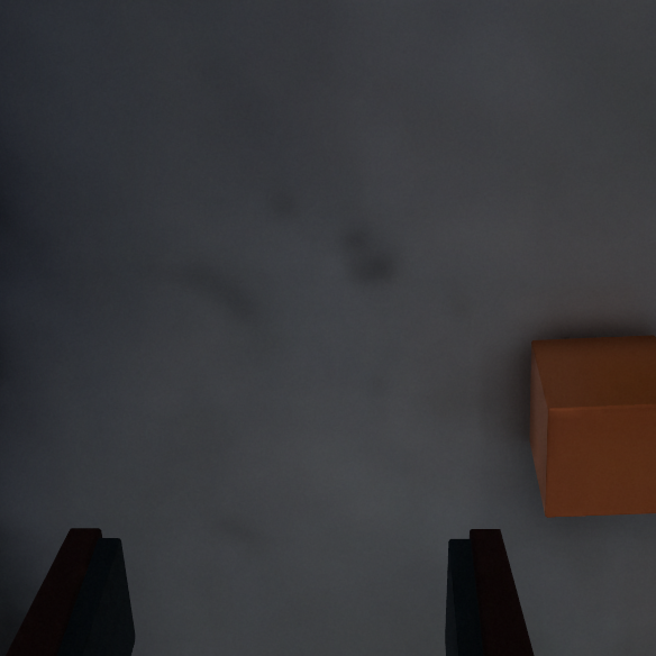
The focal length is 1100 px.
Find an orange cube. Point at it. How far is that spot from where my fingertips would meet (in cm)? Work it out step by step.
Where the fingertips would meet: at (288, 581), depth: about 16.0 cm
Orange cube: at (620, 392), depth: about 22.4 cm
Forward = object depth - fingertip depth = 22.4 - 16.0 = 6.4 cm
Right of the fingertips: about 6.2 cm
Down from the fingertips: about -2.6 cm
Distance = sqrt(forward^2 + right^2 + down^2) = sqrt(6.4^2 + 6.2^2 + (-2.6)^2) = 9.3 cm
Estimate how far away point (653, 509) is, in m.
0.23
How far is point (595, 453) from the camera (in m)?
0.22
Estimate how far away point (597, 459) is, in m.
0.23
